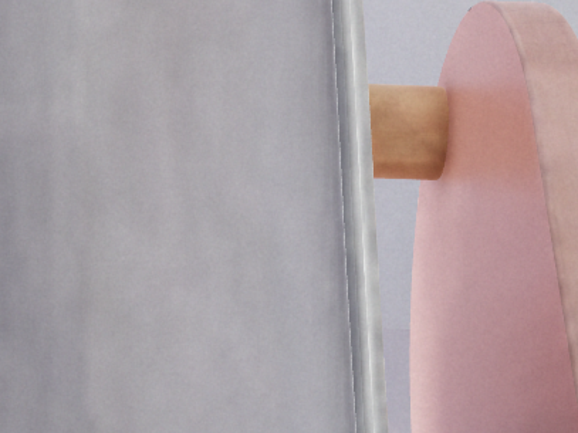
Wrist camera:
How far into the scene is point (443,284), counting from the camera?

34.9 cm.

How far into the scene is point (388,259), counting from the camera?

76.5 cm.

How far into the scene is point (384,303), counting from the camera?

78.8 cm.

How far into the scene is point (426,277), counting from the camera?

38.0 cm.

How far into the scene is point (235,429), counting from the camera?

10.3 cm.

